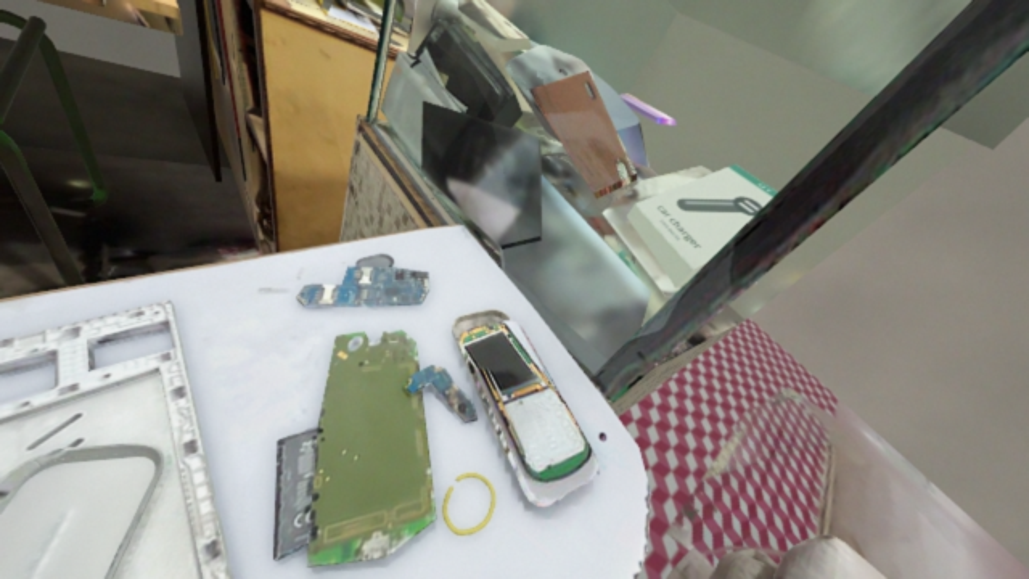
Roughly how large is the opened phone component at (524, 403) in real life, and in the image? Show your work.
Physical size ≈ 11.7 cm
Endpoints: (485, 325), (569, 493)
Apparent size = sqrt((569 - 485)^2 + (493 - 325)^2) = 188 px
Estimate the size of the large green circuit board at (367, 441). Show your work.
Physical size ≈ 12.4 cm
Endpoints: (363, 331), (372, 559)
Apparent size = sqrt((372 - 363)^2 + (559 - 331)^2) = 228 px
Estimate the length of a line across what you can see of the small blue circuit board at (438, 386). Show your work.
Physical size ≈ 4.3 cm
Endpoints: (415, 374), (474, 406)
Apparent size = sqrt((474 - 415)^2 + (406 - 374)^2) = 67 px
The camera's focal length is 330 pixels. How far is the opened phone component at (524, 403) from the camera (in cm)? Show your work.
Depth = focal length * physical size / apparent size = 330 * 11.7 / 188 = 20.5 cm
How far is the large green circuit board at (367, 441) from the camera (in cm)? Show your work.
Depth = focal length * physical size / apparent size = 330 * 12.4 / 228 = 17.9 cm
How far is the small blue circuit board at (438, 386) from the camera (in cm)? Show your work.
Depth = focal length * physical size / apparent size = 330 * 4.3 / 67 = 21.2 cm
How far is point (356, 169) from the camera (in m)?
0.499
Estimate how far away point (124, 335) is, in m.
0.188
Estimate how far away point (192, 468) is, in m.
0.153
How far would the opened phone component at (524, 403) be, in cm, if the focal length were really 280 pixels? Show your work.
Depth = focal length * physical size / apparent size = 280 * 11.7 / 188 = 17.4 cm
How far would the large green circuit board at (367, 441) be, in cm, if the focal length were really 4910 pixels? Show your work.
Depth = focal length * physical size / apparent size = 4910 * 12.4 / 228 = 267.0 cm
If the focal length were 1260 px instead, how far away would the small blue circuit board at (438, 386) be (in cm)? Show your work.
Depth = focal length * physical size / apparent size = 1260 * 4.3 / 67 = 80.9 cm
